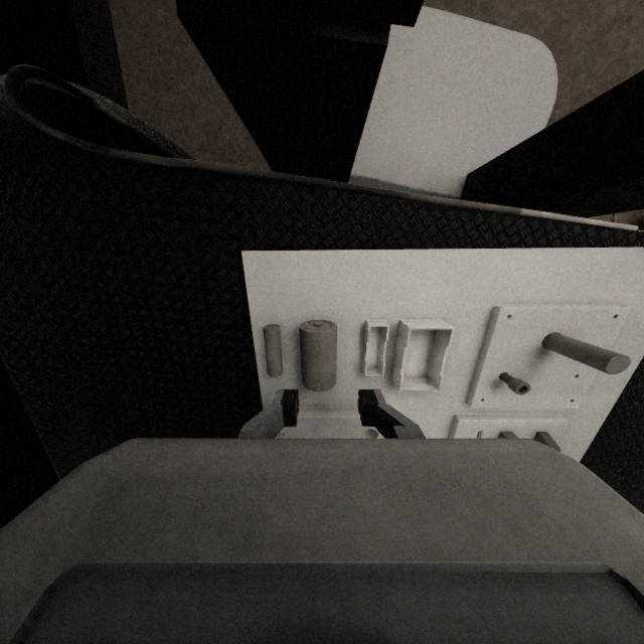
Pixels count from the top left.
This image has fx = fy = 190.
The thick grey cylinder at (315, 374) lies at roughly 162 mm from the camera.
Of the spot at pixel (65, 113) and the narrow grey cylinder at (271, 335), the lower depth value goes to the narrow grey cylinder at (271, 335).
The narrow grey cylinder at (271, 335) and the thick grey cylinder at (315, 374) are 53 mm apart.
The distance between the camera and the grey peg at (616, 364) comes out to 134 mm.
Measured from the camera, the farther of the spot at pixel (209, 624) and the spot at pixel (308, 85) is the spot at pixel (308, 85).
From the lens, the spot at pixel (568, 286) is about 165 mm away.
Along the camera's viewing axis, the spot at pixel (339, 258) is 162 mm out.
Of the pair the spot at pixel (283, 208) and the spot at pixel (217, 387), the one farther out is the spot at pixel (217, 387).
